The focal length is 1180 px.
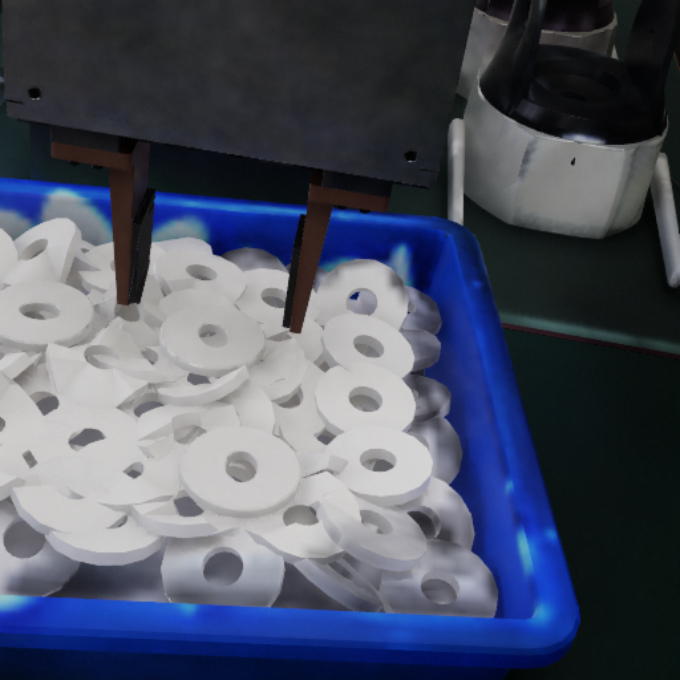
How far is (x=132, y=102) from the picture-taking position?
381 mm

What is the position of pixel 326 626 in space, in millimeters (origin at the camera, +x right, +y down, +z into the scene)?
(-4, 87, 359)

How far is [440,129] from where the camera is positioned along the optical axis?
1.237 ft

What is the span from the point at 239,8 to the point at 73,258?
0.175 metres

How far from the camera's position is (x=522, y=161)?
666 mm

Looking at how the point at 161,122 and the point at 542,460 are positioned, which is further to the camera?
the point at 542,460

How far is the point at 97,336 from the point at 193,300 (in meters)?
0.048

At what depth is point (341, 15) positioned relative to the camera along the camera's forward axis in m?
0.358

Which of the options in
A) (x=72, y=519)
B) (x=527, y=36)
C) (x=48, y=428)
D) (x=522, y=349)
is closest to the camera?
(x=72, y=519)

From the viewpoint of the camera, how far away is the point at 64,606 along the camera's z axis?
351 mm

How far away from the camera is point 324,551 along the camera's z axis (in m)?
0.395

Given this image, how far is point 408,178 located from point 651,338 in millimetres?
276

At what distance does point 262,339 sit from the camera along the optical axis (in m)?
0.479

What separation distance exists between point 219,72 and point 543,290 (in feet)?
1.029

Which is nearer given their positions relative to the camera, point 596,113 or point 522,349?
point 522,349

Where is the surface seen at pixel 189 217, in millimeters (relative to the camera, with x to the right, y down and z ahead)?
(-69, -56, 542)

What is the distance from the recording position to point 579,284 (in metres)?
0.651
